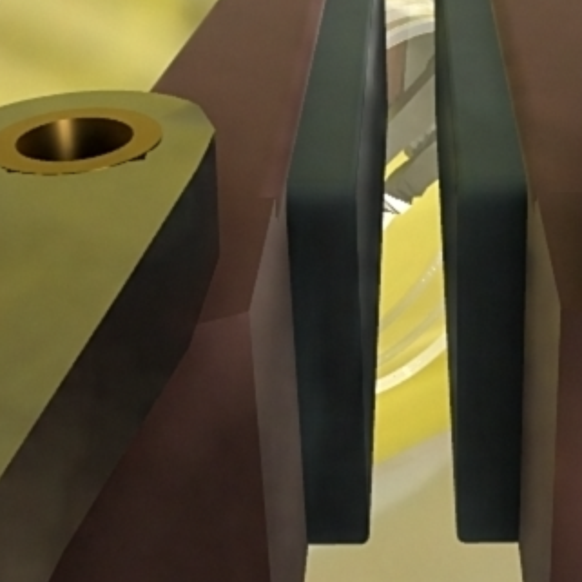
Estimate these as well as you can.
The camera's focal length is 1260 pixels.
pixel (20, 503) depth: 2.9 cm.
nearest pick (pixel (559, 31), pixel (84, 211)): Pixel (84, 211).
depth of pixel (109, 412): 3.4 cm.
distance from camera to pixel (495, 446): 5.9 cm.
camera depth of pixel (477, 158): 5.5 cm.
